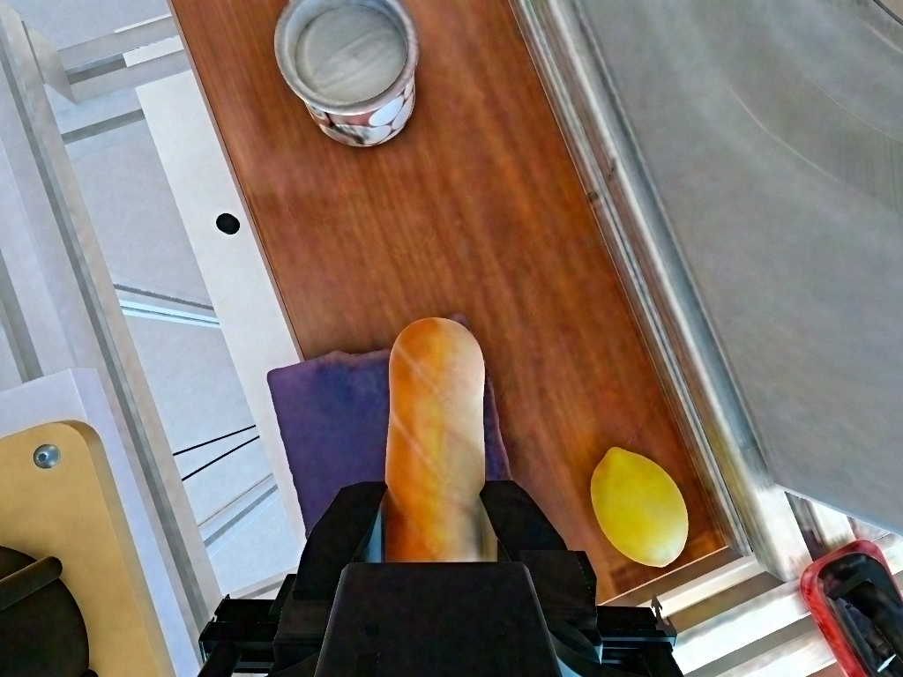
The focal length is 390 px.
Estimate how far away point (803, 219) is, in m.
0.118
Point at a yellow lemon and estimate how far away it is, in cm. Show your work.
Pixel: (654, 526)
Edge pixels: (608, 538), (670, 476)
Size in pixels = sqrt((670 - 608)**2 + (538 - 476)**2) = 88 px
True size ~ 4.1 cm
Distance = focal length * true size / size in pixels = 390 * 4.1 / 88 = 18.2 cm
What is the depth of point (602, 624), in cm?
9.0
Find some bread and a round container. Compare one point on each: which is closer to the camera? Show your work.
Bread: at (425, 508), depth ~ 11.5 cm
Round container: at (324, 57), depth ~ 19.1 cm
Compare the depths: 11.5 < 19.1
Answer: bread
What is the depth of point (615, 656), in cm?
8.5
